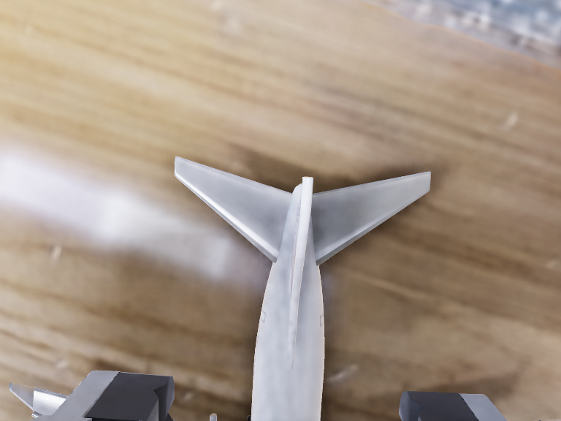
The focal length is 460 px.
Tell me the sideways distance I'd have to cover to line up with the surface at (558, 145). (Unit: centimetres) 6.9 centimetres to the right.
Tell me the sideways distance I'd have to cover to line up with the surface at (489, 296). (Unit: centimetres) 5.4 centimetres to the right.
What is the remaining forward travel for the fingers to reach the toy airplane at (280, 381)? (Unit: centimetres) 1.2 centimetres.
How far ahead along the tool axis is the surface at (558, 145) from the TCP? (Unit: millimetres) 35 millimetres.
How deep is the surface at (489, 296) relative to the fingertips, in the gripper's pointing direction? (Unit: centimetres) 3.5 centimetres.
